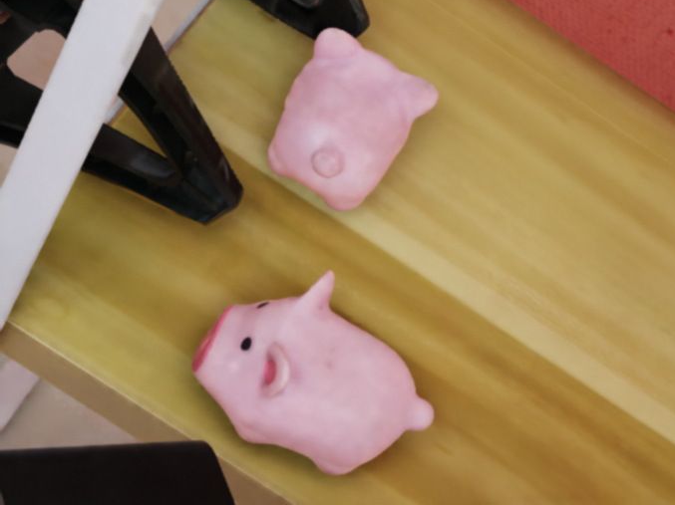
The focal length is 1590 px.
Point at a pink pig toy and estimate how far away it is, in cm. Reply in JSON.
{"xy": [272, 373], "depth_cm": 32.6}
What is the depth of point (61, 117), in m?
0.286
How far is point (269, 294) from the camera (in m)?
0.372
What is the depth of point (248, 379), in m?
0.332
